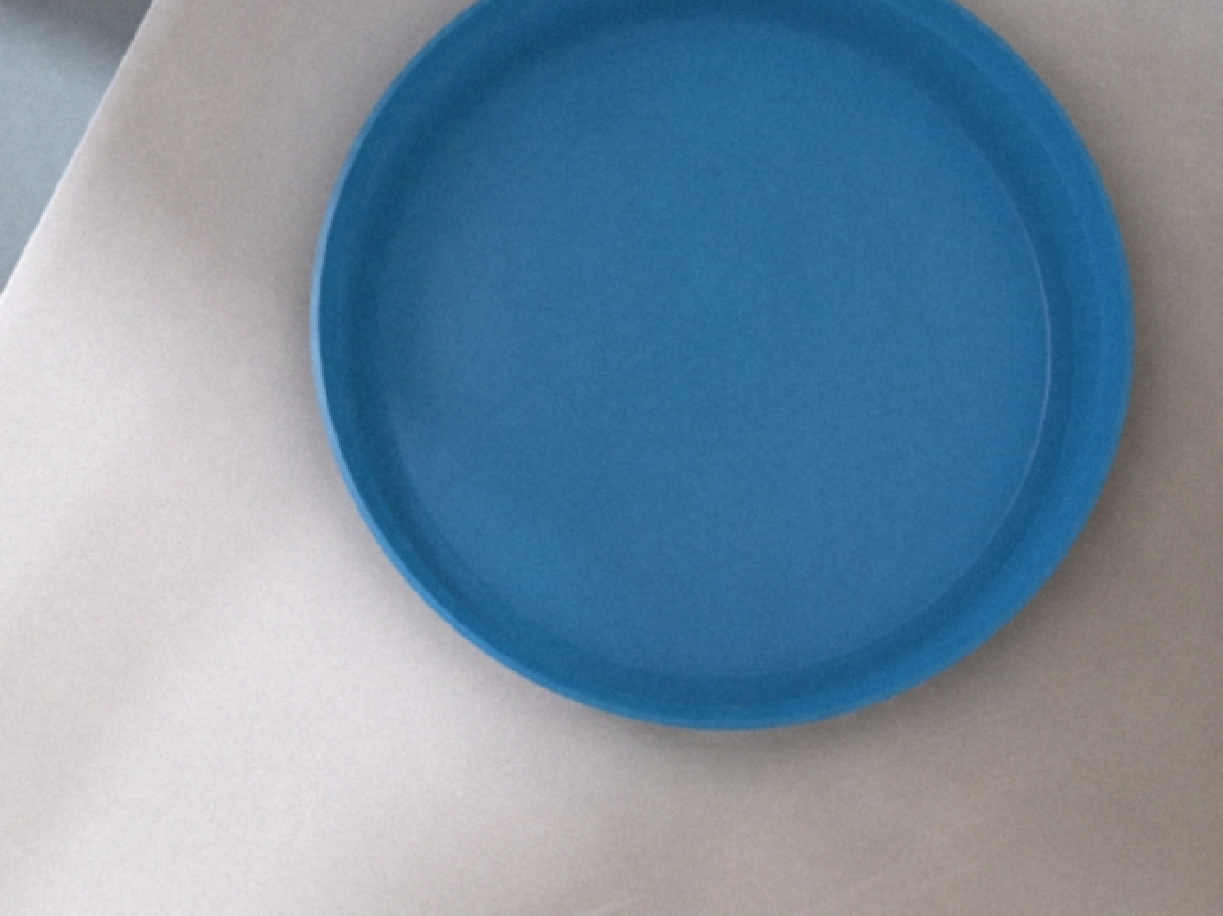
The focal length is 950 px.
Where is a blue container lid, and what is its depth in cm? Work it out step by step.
Location: (753, 189)
Edges: (310, 328), (1134, 328)
Size in the image = 1134 − 310 = 824 px
Real size ≈ 13.5 cm
Depth = focal length × real size / size in the image = 950 × 13.5 / 824 = 15.6 cm
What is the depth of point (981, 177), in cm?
17.2
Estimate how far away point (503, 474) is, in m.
0.164
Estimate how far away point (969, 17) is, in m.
0.158
